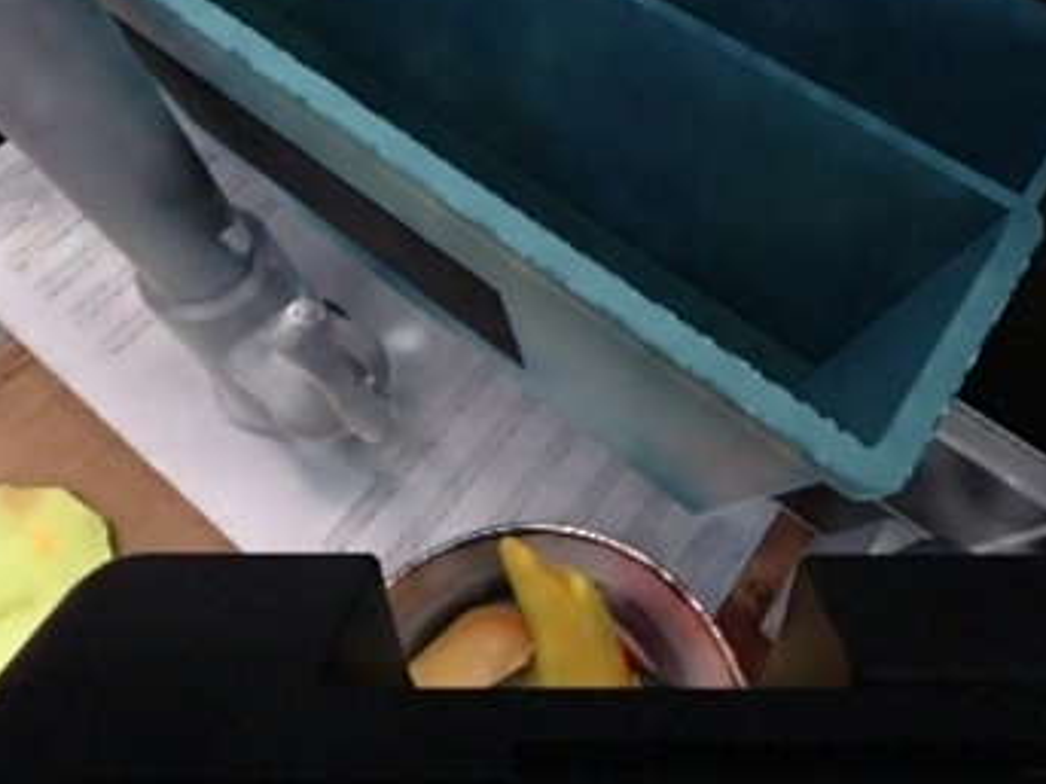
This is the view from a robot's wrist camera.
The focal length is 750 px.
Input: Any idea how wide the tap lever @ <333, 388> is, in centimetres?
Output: 3.3 cm, roughly.
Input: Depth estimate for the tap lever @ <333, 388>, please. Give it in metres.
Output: Looks like 0.185 m.
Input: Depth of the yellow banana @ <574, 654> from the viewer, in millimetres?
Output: Its depth is about 144 mm.
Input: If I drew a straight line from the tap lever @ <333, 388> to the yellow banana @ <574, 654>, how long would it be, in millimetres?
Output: Around 86 mm.
